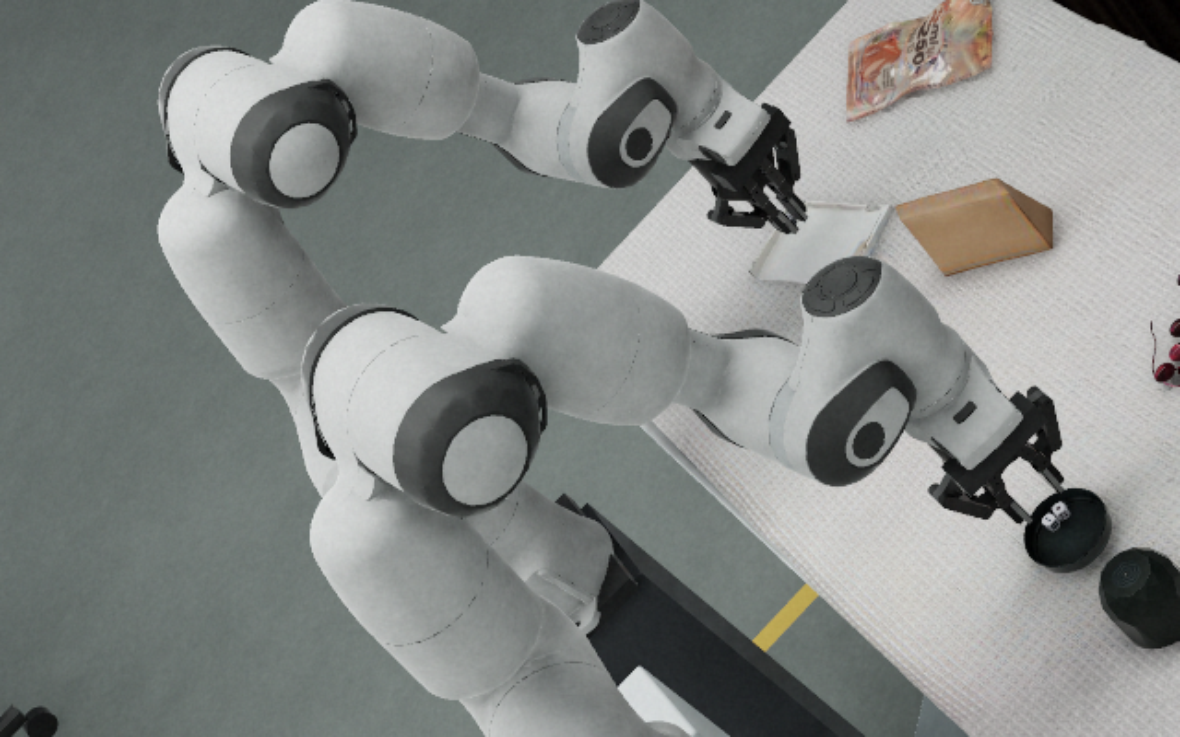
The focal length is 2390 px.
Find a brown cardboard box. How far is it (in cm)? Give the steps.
Position in the image: (979, 223)
Endpoints: (918, 241), (1048, 206)
Apparent size = sqrt((1048 - 918)**2 + (241 - 206)**2) = 135 px
True size ~ 13.2 cm
Distance = focal length * true size / apparent size = 2390 * 13.2 / 135 = 233.7 cm
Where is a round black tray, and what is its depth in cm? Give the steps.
Position in the image: (1083, 520)
Endpoints: (1036, 563), (1100, 499)
Apparent size = sqrt((1100 - 1036)**2 + (563 - 499)**2) = 91 px
True size ~ 8.1 cm
Distance = focal length * true size / apparent size = 2390 * 8.1 / 91 = 212.7 cm
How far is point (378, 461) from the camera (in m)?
1.668
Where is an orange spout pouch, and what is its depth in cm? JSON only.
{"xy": [939, 50], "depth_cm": 259.0}
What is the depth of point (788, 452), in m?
1.922
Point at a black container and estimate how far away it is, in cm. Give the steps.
Position in the image: (1134, 573)
Endpoints: (1138, 547), (1138, 646)
Apparent size = 646 - 547 = 99 px
True size ~ 8.7 cm
Distance = focal length * true size / apparent size = 2390 * 8.7 / 99 = 210.0 cm
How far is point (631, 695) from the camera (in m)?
2.318
